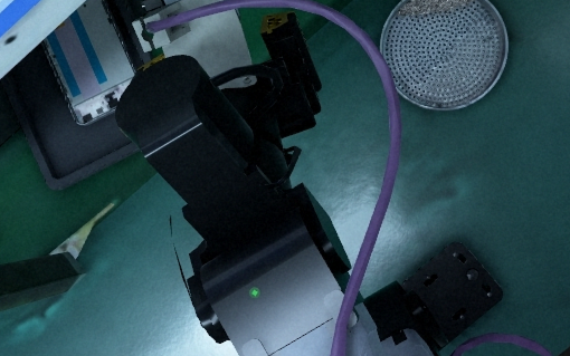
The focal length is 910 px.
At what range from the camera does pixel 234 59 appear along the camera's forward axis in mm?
590

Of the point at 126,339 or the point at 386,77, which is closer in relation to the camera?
the point at 386,77

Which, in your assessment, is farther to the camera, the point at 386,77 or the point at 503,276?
the point at 503,276

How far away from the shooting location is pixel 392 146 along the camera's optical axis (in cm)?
49.3

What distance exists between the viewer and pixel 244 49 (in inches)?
23.08

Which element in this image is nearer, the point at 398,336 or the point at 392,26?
the point at 398,336

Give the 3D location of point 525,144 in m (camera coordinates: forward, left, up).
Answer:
(0.847, -0.224, 0.031)

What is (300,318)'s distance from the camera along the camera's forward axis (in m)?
0.48

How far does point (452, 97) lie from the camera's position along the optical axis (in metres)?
0.85

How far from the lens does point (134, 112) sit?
0.51m

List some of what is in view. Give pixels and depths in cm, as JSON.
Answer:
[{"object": "round metal screw tray", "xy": [450, 73], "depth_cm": 85.3}]

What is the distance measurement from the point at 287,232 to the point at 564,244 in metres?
0.43

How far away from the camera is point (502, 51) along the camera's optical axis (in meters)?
0.84

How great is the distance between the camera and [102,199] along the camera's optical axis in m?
0.92

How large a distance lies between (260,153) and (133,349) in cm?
41.8

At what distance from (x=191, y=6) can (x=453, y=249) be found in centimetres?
38.2

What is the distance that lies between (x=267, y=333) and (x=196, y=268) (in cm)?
6.6

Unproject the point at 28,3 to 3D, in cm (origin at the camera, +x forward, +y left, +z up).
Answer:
(40.5, 11.2, 7.6)
